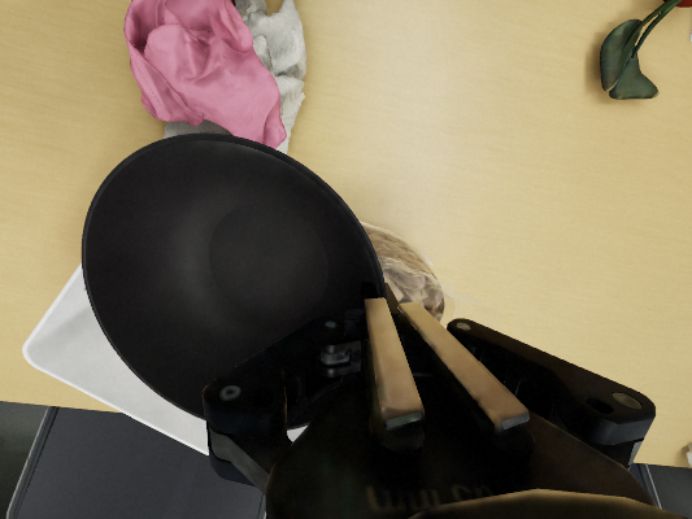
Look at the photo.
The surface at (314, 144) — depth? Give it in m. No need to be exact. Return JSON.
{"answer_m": 0.42}
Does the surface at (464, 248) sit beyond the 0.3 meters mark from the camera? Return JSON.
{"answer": true}
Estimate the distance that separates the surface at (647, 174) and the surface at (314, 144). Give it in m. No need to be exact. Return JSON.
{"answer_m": 0.51}
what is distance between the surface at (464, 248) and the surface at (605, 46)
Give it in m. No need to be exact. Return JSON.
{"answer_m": 0.30}
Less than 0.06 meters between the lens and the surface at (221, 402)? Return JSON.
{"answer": false}
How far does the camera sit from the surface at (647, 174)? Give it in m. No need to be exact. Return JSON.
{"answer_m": 0.51}
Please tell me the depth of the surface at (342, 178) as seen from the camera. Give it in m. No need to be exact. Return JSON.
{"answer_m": 0.45}
